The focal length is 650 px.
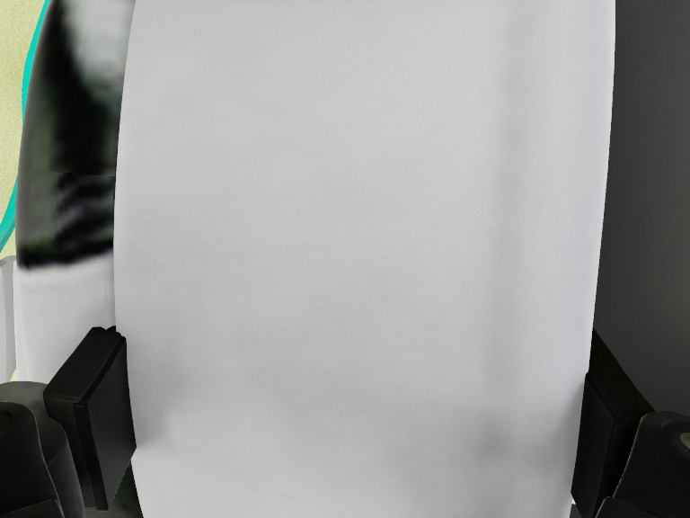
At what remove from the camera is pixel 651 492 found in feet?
0.244

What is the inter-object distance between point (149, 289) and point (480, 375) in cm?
5.6

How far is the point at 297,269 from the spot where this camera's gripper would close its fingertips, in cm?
4.0

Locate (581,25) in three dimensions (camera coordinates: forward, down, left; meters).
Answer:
(0.088, -0.032, -0.032)

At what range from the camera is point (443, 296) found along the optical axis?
0.093m

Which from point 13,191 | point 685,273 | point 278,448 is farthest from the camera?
point 685,273

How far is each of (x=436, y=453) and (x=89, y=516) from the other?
0.258 ft

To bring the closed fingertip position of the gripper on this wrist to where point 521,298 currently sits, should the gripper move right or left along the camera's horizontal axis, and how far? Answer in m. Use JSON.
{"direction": "right", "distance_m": 0.024}

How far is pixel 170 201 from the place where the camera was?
107mm

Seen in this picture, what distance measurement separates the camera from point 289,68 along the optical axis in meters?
0.099

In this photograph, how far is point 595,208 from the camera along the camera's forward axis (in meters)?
0.096

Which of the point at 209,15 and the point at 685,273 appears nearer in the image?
the point at 209,15

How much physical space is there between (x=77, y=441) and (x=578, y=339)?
7.8cm

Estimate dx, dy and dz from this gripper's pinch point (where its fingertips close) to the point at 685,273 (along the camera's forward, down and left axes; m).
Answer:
(0.211, -0.004, -0.184)

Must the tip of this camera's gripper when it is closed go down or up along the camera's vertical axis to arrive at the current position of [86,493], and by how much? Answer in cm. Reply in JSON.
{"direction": "down", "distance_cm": 2.6}

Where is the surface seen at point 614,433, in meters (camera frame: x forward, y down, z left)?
(0.092, 0.025, -0.038)

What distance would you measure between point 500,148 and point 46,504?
6.8 centimetres

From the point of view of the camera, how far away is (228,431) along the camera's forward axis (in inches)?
4.30

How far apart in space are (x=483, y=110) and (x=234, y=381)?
2.28 inches

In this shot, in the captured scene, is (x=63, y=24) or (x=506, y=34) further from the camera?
(x=63, y=24)

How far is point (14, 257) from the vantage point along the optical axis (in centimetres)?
19.5

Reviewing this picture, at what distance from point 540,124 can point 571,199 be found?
1.1cm

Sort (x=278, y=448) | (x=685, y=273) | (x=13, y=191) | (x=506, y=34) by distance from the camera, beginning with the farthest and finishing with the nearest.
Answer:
(x=685, y=273), (x=13, y=191), (x=278, y=448), (x=506, y=34)

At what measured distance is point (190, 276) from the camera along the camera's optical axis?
10.6cm

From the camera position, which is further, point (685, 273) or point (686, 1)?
point (685, 273)

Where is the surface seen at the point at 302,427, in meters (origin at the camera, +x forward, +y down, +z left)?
(0.104, 0.027, 0.007)

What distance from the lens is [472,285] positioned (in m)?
0.091
